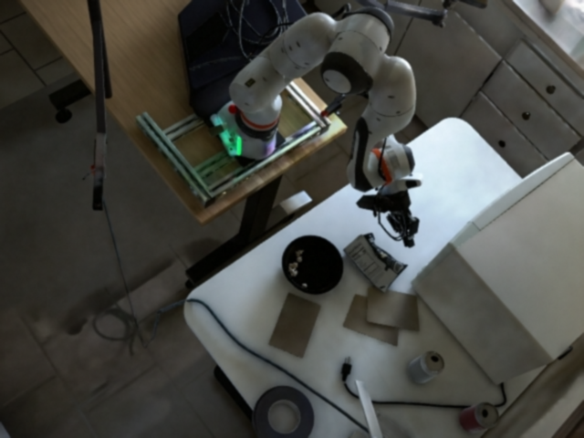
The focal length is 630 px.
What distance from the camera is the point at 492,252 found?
162.2 cm

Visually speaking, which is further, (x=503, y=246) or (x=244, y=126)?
(x=244, y=126)

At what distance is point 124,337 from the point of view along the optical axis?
2.41m

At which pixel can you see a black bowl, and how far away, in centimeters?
(318, 257), 186.1 centimeters

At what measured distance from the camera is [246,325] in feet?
5.71

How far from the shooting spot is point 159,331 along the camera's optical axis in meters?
2.44

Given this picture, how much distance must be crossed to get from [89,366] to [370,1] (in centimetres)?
162.8

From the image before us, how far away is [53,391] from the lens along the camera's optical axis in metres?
2.28

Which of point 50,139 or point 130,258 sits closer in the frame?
point 130,258

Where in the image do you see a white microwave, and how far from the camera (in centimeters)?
(517, 262), 162.2 centimeters

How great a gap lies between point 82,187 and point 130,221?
257 mm

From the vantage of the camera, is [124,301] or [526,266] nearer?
[526,266]

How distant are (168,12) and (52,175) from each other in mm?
922

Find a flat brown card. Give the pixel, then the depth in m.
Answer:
[386, 309], 1.825 m

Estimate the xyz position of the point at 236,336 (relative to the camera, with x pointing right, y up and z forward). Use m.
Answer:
(-0.152, -0.323, 1.722)

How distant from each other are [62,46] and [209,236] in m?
0.97

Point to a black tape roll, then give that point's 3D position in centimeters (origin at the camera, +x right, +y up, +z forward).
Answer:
[302, 415], at (2.7, -50.9, 161.9)

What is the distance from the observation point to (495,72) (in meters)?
2.51

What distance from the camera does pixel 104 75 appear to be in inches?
73.74

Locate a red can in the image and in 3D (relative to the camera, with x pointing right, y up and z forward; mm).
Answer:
[483, 411], at (498, -503, 1628)

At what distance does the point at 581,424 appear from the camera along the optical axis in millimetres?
1241

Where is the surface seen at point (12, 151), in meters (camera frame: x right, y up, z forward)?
(-1.189, 0.285, 2.659)

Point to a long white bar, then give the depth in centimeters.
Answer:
(364,394), 152.6 centimeters
